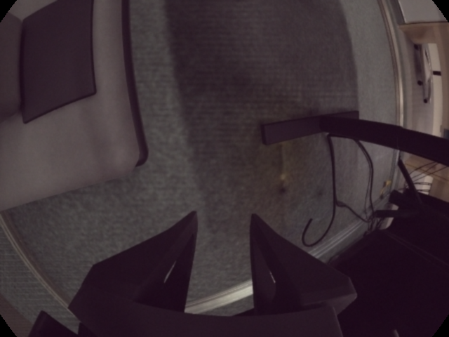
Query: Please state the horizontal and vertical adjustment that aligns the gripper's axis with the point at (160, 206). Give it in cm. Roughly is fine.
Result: Move the gripper 19 cm left and 22 cm down.
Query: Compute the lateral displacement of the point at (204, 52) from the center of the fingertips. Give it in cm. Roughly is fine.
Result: Something like 6 cm left.
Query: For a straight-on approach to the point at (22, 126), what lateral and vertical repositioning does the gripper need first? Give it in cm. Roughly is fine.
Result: Translate 33 cm left and 7 cm up.
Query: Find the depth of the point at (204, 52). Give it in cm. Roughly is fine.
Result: It's roughly 41 cm from the lens.
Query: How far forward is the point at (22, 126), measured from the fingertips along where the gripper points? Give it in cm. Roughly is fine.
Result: Still 7 cm.
